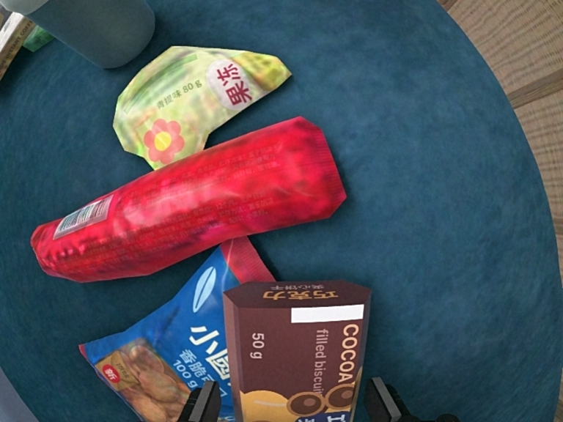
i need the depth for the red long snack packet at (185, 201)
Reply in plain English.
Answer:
Its depth is about 12.0 centimetres.
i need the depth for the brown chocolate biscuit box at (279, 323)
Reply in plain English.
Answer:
Its depth is about 10.2 centimetres.
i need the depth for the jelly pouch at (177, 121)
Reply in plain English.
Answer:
Its depth is about 14.5 centimetres.
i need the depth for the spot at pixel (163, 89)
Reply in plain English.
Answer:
Its depth is about 14.2 centimetres.
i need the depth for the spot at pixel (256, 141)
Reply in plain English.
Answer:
Its depth is about 12.7 centimetres.
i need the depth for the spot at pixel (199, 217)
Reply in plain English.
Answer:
Its depth is about 12.2 centimetres.
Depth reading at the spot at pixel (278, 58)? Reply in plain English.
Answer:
Looks like 15.0 centimetres.
